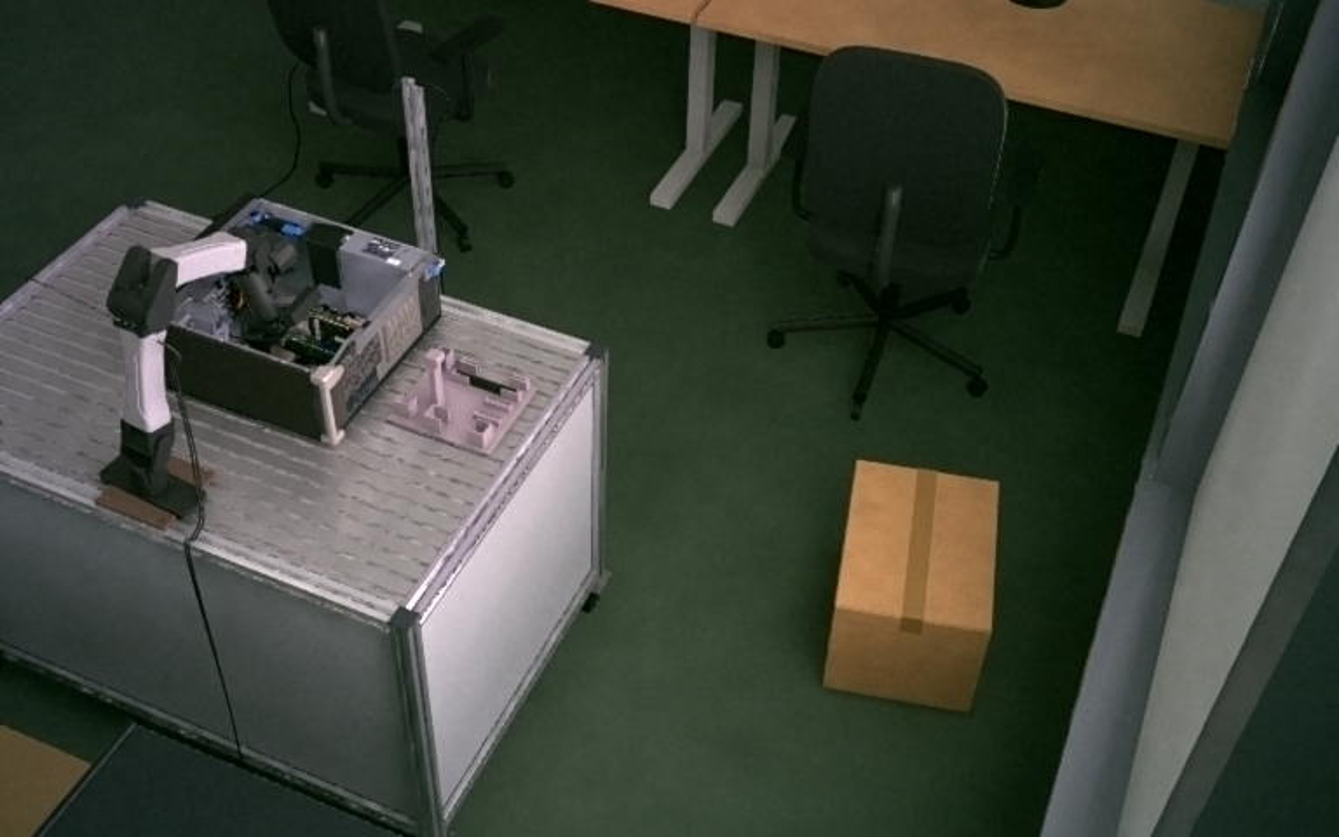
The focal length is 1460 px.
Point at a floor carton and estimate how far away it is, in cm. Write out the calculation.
Pixel: (916, 598)
Endpoints: (899, 700), (935, 471)
Size in pixels = √((935 − 899)² + (700 − 471)²) = 232 px
Real size ≈ 54.5 cm
Depth = focal length × real size ÷ size in pixels = 1460 × 54.5 ÷ 232 = 343.0 cm
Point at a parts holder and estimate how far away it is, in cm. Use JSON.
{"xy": [462, 414], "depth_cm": 284.0}
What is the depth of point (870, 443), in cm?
397.4
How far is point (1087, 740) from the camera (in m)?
2.213
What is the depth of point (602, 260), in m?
4.534
